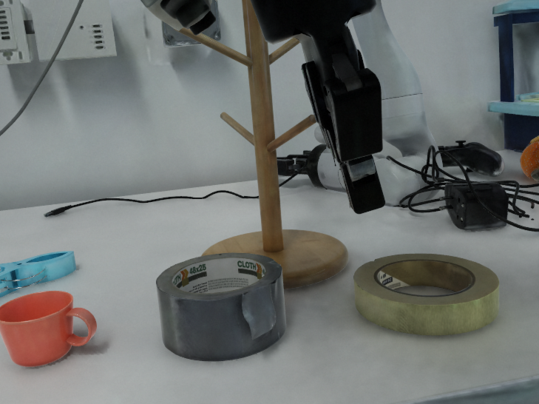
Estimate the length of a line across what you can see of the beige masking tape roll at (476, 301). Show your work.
Physical size ≈ 11.0 cm
Opposite edges: (354, 294), (498, 294)
Size in the image = 498 - 354 = 144 px
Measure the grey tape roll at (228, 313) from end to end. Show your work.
Physical size ≈ 9.7 cm
Opposite edges: (159, 314), (284, 300)
Size in the image = √((284 - 159)² + (314 - 300)²) = 126 px
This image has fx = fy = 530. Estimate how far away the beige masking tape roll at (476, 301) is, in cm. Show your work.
Distance = focal length · physical size / size in the image = 530 · 11.0 / 144 = 40.5 cm
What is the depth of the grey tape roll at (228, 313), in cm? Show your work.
Distance = focal length · physical size / size in the image = 530 · 9.7 / 126 = 40.8 cm
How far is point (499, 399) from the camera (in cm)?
33.5
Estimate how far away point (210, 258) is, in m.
0.469
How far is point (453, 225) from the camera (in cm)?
66.3
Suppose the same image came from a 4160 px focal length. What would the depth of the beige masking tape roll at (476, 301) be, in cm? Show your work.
Distance = focal length · physical size / size in the image = 4160 · 11.0 / 144 = 317.8 cm
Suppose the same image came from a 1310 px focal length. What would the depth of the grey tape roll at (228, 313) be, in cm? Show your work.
Distance = focal length · physical size / size in the image = 1310 · 9.7 / 126 = 100.8 cm
